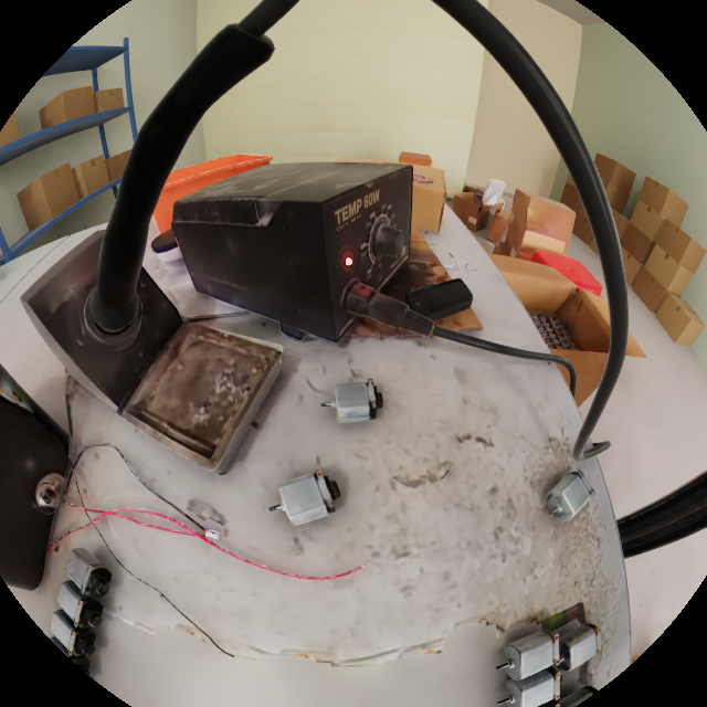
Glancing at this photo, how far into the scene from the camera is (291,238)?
0.121m

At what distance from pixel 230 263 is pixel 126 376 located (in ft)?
0.298

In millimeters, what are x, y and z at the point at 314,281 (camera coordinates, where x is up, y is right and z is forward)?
(34, -19, 133)

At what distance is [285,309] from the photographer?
0.163 m

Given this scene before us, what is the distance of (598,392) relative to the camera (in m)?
0.066

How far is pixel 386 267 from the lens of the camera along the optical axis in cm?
18.9

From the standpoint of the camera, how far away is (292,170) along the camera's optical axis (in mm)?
173

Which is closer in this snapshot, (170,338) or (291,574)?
(291,574)

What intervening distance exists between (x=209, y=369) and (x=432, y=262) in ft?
0.671

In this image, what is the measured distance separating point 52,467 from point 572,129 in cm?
23.4

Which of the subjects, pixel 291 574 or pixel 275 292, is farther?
pixel 275 292

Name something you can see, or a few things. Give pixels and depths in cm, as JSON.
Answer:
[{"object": "black soldering station", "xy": [252, 231], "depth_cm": 13.2}, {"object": "black cable", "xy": [594, 203], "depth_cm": 3.1}, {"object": "small motor", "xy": [299, 494], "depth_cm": 10.1}, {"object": "black soldering iron stand", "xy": [147, 380], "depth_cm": 12.9}]

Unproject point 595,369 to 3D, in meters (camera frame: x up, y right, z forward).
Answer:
(-0.031, 0.476, 0.423)

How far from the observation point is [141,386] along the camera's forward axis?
12.5cm

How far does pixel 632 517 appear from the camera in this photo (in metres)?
0.335

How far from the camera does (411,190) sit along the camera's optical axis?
0.601 feet

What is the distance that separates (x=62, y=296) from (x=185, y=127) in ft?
0.403

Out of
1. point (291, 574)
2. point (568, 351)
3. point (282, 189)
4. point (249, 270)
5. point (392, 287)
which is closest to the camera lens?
point (291, 574)
